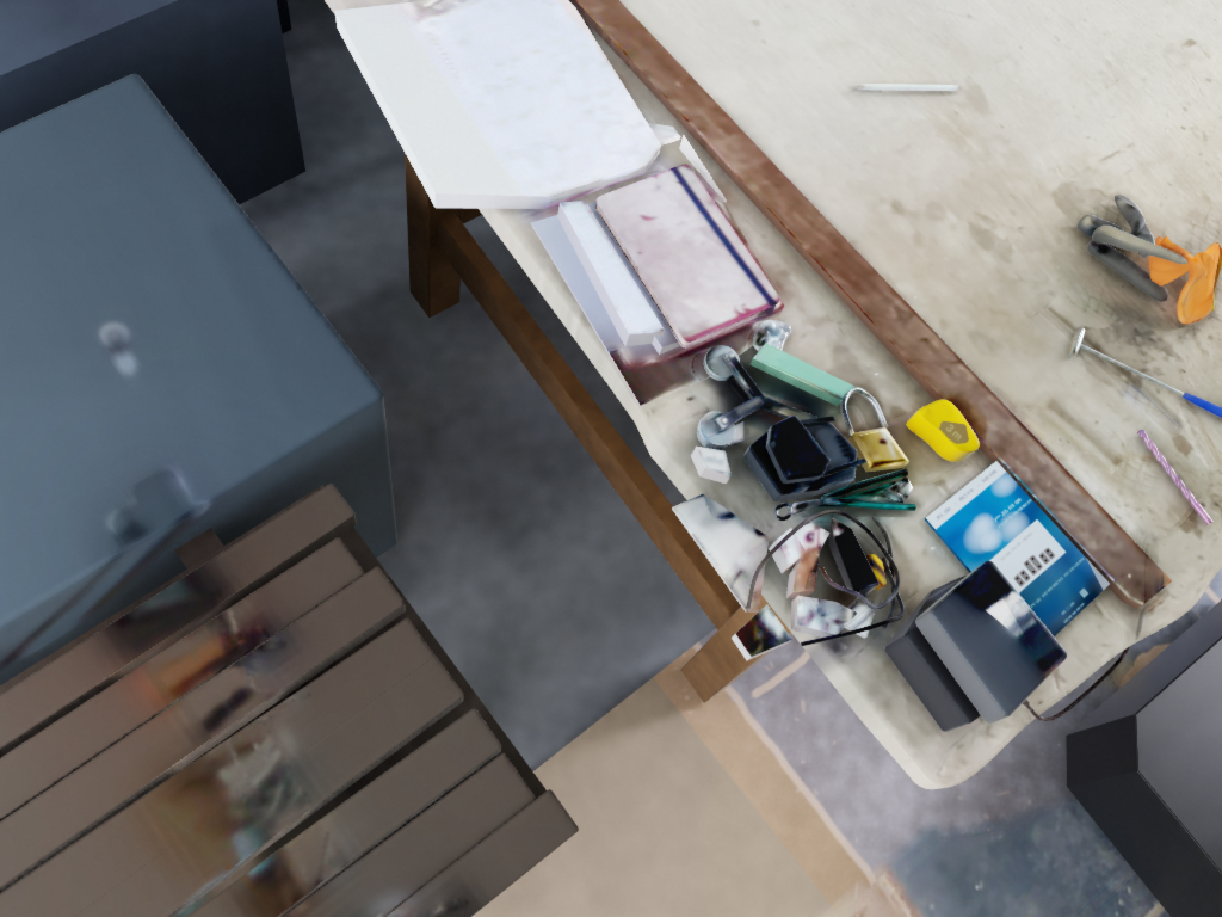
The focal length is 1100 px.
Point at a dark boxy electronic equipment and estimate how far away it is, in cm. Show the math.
Position in the image: (994, 664)
Opposite edges: (917, 696), (1028, 606)
Size in pixels = √((1028 − 917)² + (696 − 606)²) = 143 px
True size ≈ 13.9 cm
Depth = focal length × true size / size in pixels = 1100 × 13.9 / 143 = 106.9 cm
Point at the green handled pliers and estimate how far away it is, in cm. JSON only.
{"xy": [893, 497], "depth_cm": 117.1}
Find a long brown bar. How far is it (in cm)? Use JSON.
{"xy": [1091, 535], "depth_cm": 117.6}
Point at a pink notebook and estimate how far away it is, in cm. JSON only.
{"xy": [665, 217], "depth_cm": 124.2}
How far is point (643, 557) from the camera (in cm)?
198.7
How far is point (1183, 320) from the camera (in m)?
1.307
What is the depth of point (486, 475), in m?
2.003
